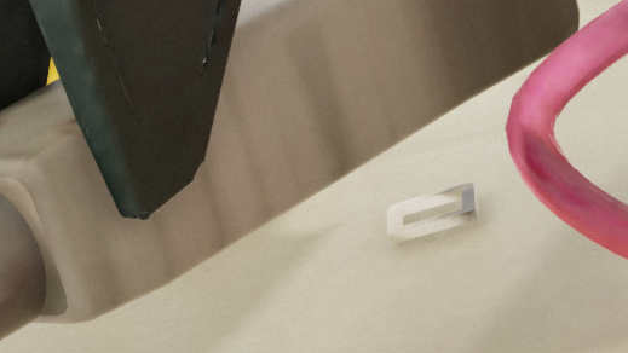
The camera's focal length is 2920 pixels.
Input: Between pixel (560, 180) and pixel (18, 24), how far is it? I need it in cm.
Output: It comes to 7.1 cm.
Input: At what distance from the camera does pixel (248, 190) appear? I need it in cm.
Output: It's 36.0 cm away.
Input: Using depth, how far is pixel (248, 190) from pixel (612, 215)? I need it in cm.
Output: It comes to 4.5 cm.
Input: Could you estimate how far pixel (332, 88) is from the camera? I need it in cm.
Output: Maybe 37.2 cm.
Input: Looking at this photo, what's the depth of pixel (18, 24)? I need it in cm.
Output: I'd say 36.8 cm.
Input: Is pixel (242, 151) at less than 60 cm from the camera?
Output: Yes
